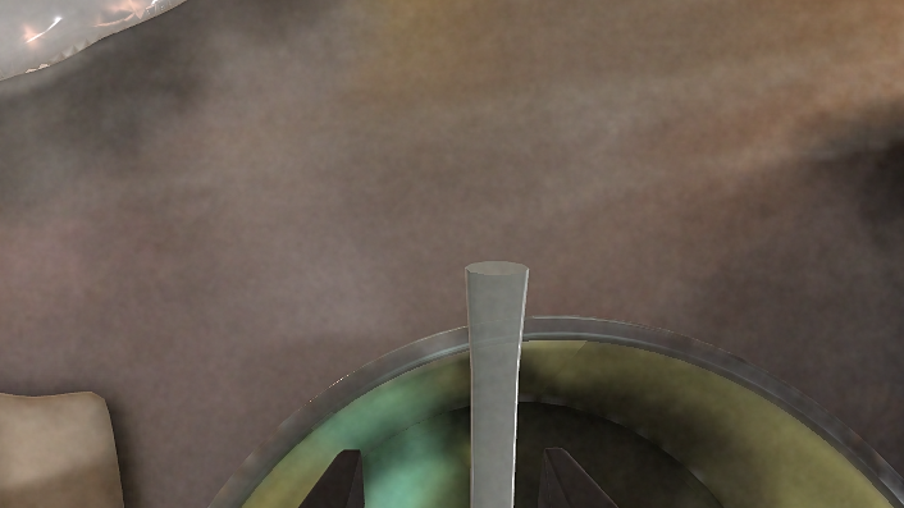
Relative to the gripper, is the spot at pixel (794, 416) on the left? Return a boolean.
false
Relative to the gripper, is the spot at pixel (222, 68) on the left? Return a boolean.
true
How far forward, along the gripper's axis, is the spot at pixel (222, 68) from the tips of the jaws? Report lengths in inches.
Roughly 5.7 in.
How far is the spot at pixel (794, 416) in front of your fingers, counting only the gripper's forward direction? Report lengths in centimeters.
The spot at pixel (794, 416) is 0.7 cm ahead.
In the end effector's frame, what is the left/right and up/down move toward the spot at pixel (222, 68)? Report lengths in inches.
Go 2.8 in to the left and 1.3 in up.
